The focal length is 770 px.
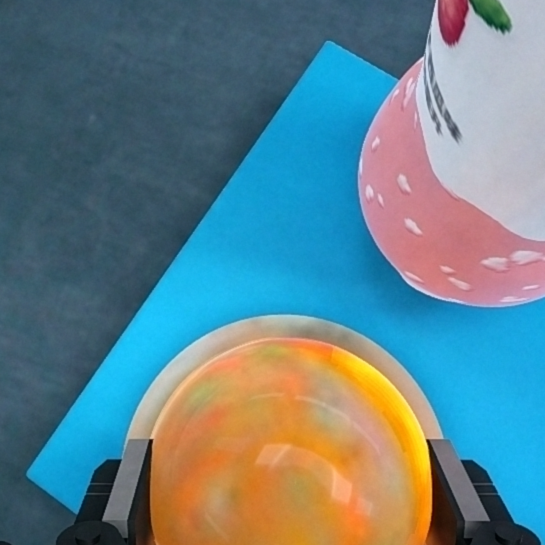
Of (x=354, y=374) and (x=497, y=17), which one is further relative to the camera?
(x=354, y=374)

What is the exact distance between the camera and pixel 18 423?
0.892 ft

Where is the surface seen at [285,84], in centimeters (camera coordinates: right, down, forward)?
(0.5, -7.4, 30.2)

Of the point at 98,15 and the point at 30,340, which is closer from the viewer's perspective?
the point at 30,340

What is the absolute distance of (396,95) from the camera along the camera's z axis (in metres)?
0.172

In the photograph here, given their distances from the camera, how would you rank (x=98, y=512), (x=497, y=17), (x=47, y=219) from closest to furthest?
1. (x=497, y=17)
2. (x=98, y=512)
3. (x=47, y=219)

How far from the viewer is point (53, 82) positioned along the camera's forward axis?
0.301 meters

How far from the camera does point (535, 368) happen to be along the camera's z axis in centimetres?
22.8

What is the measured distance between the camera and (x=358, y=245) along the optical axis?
23.5 centimetres

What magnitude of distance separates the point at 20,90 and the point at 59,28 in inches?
1.19

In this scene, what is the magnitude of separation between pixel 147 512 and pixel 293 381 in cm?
4.4

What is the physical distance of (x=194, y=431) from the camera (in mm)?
168

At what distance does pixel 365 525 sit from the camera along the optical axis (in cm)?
16.0

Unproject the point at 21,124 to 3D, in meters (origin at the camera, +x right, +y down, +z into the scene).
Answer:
(-0.098, -0.058, 0.297)

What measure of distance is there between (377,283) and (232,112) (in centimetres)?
10.5

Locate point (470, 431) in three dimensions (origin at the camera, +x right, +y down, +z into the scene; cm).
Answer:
(5.7, 4.6, 22.3)

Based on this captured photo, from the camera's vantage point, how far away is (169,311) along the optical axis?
230mm

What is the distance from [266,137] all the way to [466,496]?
0.127 m

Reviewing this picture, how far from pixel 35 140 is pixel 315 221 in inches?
4.95

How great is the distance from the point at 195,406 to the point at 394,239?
2.36 inches

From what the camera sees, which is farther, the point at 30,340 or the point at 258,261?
the point at 30,340

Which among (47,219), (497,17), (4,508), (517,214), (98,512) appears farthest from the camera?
(47,219)

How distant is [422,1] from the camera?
0.311 metres
